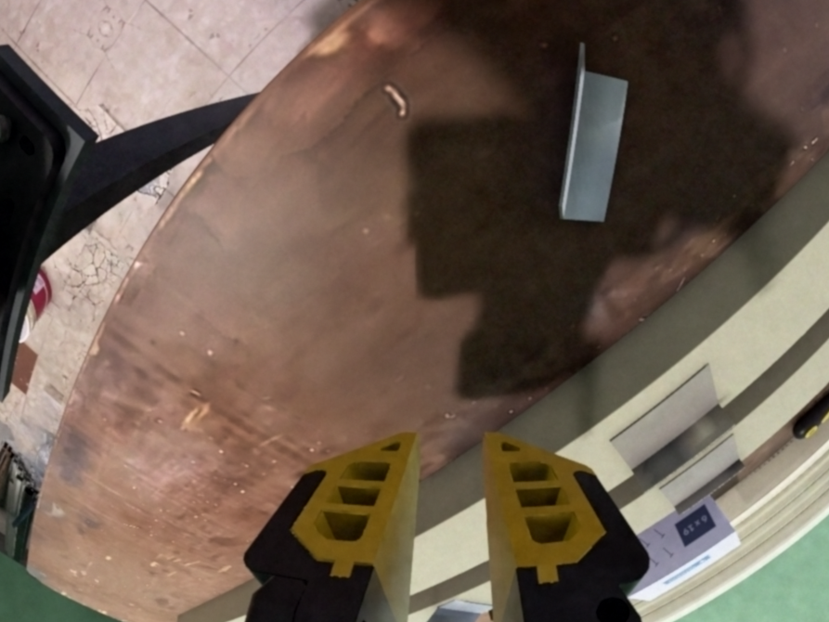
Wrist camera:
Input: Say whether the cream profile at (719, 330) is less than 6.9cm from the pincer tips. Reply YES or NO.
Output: NO
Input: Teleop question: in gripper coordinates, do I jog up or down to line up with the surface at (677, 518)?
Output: down
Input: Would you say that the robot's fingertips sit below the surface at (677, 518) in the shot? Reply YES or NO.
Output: NO
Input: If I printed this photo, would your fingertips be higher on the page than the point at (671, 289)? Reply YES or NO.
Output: NO
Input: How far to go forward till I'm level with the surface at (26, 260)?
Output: around 3.1cm
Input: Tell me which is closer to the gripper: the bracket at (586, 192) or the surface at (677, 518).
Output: the bracket at (586, 192)
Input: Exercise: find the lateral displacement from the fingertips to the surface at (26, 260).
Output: 20.7cm to the left
